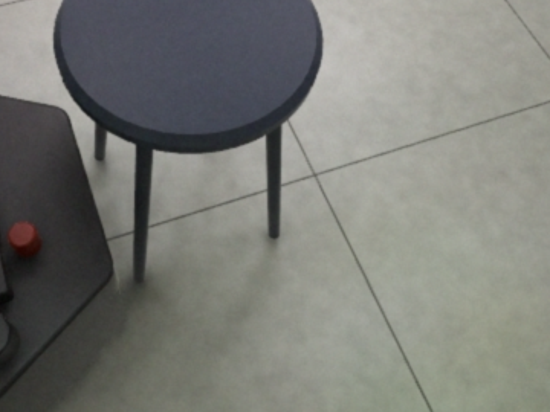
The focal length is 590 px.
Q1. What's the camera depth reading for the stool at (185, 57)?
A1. 64 cm.

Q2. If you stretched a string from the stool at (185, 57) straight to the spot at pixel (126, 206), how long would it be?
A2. 47 cm.

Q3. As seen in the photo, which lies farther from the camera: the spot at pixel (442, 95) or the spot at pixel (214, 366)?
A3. The spot at pixel (442, 95).

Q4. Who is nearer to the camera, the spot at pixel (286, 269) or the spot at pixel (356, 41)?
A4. The spot at pixel (286, 269).

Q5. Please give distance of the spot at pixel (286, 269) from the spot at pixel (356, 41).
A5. 55 cm.

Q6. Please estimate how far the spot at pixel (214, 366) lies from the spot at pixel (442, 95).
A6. 72 cm.

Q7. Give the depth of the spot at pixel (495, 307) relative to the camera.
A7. 108 cm.

